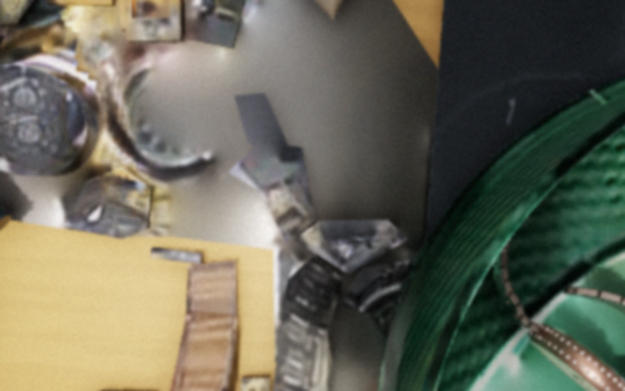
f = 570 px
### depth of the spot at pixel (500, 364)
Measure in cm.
19.7 cm

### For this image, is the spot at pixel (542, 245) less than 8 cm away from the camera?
No

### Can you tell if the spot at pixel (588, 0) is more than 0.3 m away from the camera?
No

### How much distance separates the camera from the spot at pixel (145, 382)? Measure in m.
0.211 m

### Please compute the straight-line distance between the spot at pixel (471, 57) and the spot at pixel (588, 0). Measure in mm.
46 mm

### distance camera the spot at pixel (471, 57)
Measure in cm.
20.2 cm

